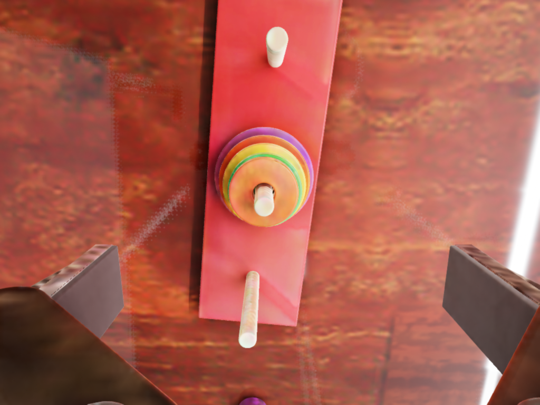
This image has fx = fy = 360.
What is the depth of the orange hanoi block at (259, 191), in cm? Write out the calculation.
Actual size ≈ 3.0 cm
Edge pixels: (228, 191), (299, 191)
Apparent size = 299 − 228 = 71 px
Distance = focal length × actual size ÷ apparent size = 360 × 3.0 ÷ 71 = 15.2 cm
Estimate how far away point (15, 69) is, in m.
0.190
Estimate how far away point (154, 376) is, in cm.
23.9
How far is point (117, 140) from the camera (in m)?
0.199
